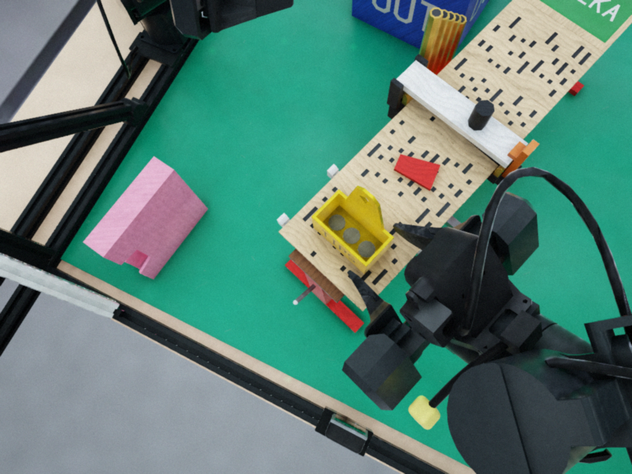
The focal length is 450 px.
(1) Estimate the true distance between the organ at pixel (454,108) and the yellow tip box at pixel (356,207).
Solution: 14.2 cm
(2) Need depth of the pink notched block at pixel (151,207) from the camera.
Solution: The camera is 48.1 cm from the pink notched block at pixel (151,207).
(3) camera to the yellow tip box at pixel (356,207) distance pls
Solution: 39.7 cm from the camera.
